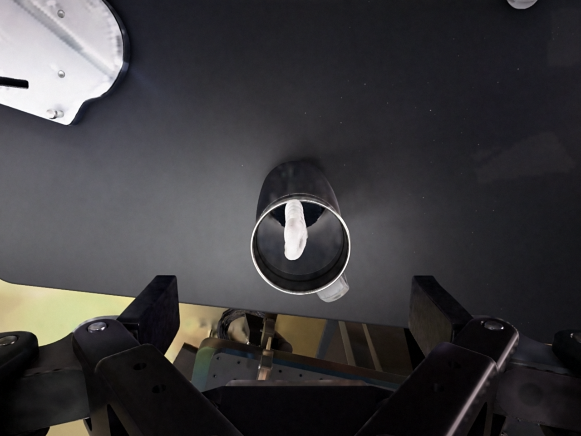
[request] Work out how far left or right the point at (350, 67) is from the claw.
[A] 3.0 inches right
[B] 3.0 inches left
[reply] A
[request] sideways + vertical offset from gripper axis to the white twisted utensil
[reply] 0.0 inches right, 0.3 inches up
[request] Check: the point at (243, 61) lies to the left of the end effector?
[A] Yes
[B] No
[reply] A
[request] From the wrist camera, does the point at (326, 215) show up left or right of the gripper?
[A] right
[B] left
[reply] A
[request] Would the white twisted utensil remain out ahead of the end effector after it moves 5 inches forward?
[A] No
[B] Yes
[reply] A
